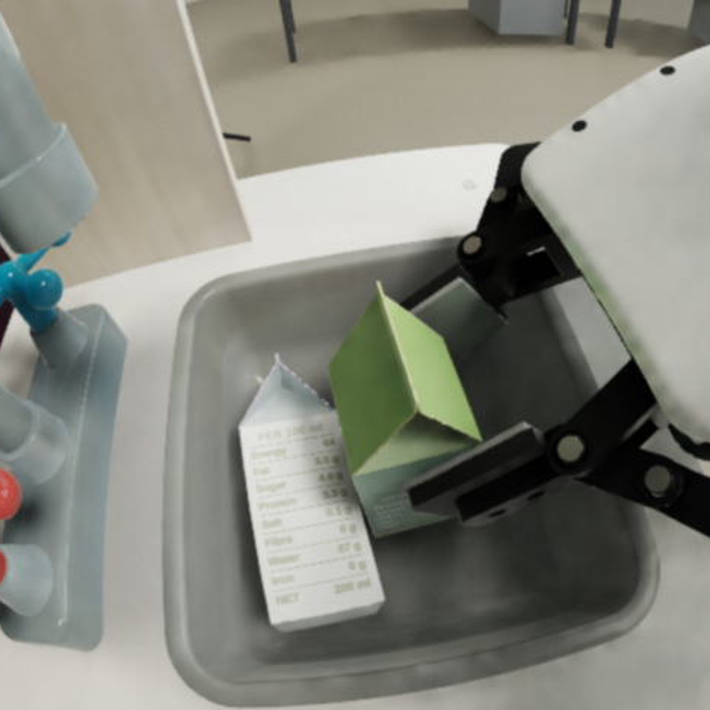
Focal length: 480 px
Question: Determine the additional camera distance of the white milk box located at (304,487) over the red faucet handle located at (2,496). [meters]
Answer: Around 0.073 m, I think.

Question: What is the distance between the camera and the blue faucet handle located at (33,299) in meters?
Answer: Maybe 0.118 m.

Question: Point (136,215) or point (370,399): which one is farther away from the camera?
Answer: Farther: point (136,215)

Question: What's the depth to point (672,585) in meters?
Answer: Point (672,585) sits about 0.107 m away.

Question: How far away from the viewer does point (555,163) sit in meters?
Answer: Estimated at 0.116 m.

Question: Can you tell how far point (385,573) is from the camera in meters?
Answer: The camera is 0.174 m from point (385,573).

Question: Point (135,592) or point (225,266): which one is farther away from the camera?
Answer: Looks like point (225,266).

